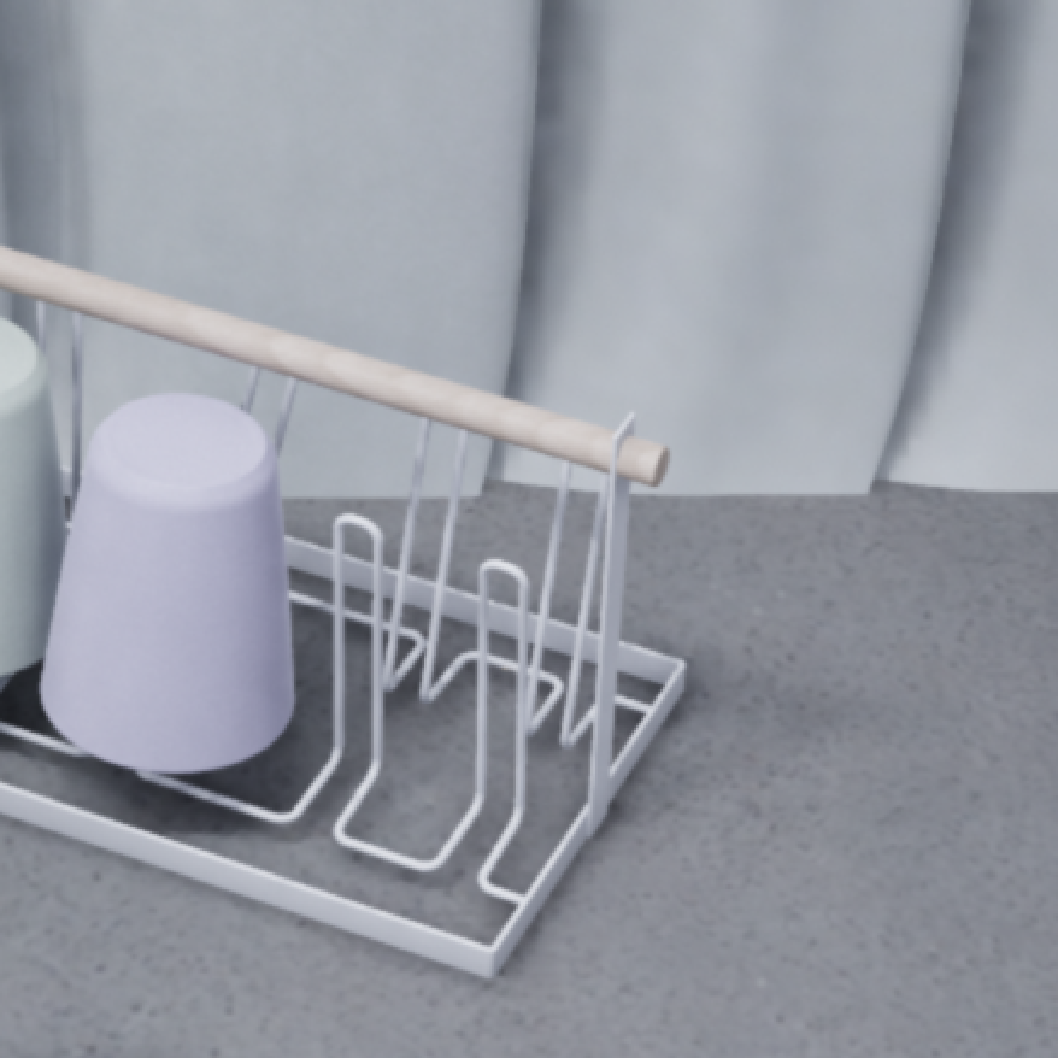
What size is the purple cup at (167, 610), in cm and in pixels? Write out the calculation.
True span ≈ 12.4 cm
Edge pixels: (167, 393), (167, 773)
Span in the image = 773 - 393 = 380 px
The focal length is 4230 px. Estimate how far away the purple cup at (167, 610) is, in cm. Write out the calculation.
Distance = focal length · true span / span in the image = 4230 · 12.4 / 380 = 138.0 cm
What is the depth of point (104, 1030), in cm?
135.0
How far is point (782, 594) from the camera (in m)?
1.54
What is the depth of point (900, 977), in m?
1.39
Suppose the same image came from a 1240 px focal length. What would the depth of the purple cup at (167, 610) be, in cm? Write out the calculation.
Distance = focal length · true span / span in the image = 1240 · 12.4 / 380 = 40.5 cm
